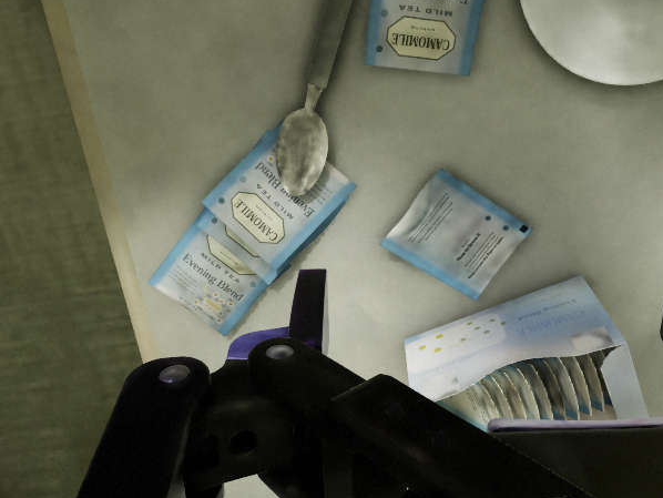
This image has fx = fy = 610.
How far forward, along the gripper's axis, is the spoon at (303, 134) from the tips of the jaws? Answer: 22.3 centimeters
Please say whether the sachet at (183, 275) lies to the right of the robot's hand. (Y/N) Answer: N
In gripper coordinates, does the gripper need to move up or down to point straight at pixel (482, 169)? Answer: down
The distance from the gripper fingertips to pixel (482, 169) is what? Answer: 23.5 centimeters
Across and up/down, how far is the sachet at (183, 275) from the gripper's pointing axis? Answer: left 15.1 centimeters, then down 10.1 centimeters
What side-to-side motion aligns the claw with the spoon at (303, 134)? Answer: left 6.6 centimeters
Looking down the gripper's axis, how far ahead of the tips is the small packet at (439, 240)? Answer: 22.4 centimeters
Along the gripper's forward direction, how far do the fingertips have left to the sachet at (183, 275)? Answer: 22.7 centimeters
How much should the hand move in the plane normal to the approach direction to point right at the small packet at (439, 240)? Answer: right 2.3 centimeters, then down 7.4 centimeters
